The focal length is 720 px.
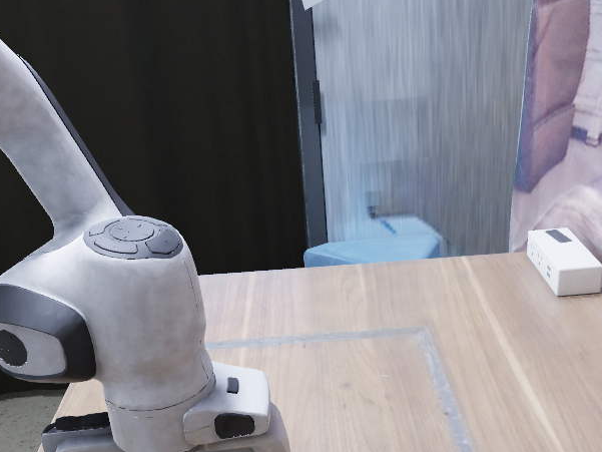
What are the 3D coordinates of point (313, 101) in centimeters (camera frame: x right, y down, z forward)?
(3.6, -37.2, 217.0)

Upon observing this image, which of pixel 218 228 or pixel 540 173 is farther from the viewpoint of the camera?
pixel 218 228

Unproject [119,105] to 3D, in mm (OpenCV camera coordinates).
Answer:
(-516, -342, 2088)

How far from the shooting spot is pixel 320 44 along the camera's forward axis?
2127mm

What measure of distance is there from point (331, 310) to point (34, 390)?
1744 millimetres

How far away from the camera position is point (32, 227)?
2.188m

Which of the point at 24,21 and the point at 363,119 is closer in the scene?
the point at 24,21

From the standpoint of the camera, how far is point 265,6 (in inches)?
80.06

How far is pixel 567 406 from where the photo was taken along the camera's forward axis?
801 millimetres

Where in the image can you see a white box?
(554, 252)

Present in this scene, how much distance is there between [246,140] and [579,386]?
147.4 centimetres

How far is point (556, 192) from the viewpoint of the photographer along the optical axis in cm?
120.1

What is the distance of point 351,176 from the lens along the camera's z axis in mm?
2274

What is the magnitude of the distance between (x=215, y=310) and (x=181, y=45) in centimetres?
118.6

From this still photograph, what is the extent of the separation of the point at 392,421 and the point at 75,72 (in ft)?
5.225

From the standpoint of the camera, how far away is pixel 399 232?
2.350m

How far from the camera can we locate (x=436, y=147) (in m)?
2.261

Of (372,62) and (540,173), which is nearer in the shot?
(540,173)
